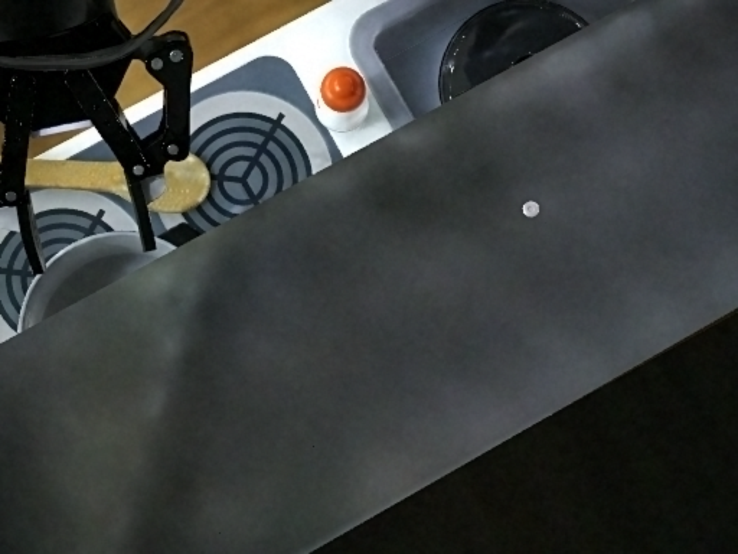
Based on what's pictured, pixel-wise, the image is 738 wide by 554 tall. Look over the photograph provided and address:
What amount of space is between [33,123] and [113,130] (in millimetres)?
38

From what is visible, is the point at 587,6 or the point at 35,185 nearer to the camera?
the point at 35,185

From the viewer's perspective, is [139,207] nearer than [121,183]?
Yes

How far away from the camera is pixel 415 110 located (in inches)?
53.57

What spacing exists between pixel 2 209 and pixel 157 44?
11.2 cm

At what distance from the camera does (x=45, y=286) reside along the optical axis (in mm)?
1224

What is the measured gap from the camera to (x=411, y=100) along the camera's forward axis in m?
1.36

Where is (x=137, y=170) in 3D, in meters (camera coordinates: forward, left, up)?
(0.960, 0.113, 0.052)

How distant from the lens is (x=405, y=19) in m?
1.30

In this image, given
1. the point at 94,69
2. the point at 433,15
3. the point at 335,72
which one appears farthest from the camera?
the point at 433,15

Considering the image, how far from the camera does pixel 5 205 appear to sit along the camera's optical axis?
0.96m

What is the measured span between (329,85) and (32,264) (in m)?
0.32

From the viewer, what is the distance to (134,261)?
4.145 feet

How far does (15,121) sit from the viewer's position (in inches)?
36.88

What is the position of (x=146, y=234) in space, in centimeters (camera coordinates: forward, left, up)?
(97.5, 11.0, 2.1)

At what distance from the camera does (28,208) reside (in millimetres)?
961

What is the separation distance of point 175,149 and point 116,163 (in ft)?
1.04

